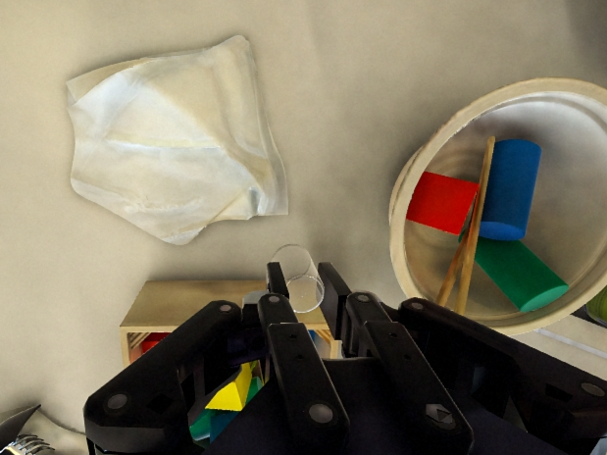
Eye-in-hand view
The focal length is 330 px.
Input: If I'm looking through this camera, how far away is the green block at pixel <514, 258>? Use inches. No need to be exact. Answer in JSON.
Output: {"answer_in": 9}
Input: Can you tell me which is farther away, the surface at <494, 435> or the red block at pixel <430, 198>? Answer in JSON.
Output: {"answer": "red block at pixel <430, 198>"}
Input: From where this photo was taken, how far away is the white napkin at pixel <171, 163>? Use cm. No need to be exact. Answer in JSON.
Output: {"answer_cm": 21}
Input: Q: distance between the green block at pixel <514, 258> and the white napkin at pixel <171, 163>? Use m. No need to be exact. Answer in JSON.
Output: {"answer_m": 0.23}
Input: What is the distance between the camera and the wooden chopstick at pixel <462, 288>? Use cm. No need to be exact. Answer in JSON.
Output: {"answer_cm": 22}
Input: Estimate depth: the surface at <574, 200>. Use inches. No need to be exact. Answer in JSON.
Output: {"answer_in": 10}
